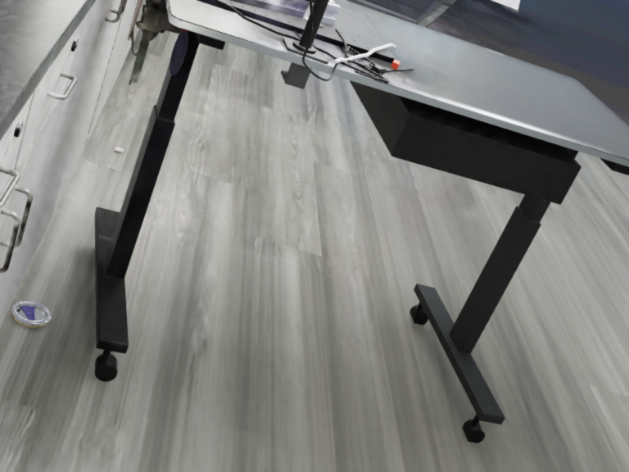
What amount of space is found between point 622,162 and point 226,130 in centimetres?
195.5

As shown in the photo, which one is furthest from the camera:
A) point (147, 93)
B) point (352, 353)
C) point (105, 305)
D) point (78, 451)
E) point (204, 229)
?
point (147, 93)

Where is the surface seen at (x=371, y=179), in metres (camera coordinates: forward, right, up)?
(3.818, 0.232, 0.231)

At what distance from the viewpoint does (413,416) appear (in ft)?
8.064

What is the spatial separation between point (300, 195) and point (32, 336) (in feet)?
4.691

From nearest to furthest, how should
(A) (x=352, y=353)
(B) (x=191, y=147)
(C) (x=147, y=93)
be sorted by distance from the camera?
(A) (x=352, y=353) < (B) (x=191, y=147) < (C) (x=147, y=93)

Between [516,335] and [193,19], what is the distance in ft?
5.786

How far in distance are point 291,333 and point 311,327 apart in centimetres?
8.7

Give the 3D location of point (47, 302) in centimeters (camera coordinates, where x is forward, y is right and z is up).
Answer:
(231.2, -65.4, -16.3)

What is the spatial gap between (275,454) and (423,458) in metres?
0.406

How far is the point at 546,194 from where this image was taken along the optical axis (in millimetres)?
2134

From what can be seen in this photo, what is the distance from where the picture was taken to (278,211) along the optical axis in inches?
127.47

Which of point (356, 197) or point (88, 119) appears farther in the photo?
point (356, 197)

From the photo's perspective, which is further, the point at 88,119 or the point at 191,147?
the point at 191,147

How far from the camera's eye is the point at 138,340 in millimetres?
2314

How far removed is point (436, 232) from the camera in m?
3.584

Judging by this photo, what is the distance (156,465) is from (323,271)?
1.132 meters

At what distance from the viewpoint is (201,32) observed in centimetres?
172.9

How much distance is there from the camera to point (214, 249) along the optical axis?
2.843 m

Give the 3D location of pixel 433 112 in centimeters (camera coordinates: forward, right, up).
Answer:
(204.0, 25.9, 26.8)

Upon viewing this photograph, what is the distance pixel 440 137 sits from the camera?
2009 millimetres

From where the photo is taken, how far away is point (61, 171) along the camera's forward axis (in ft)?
7.531

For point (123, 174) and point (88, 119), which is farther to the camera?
point (123, 174)
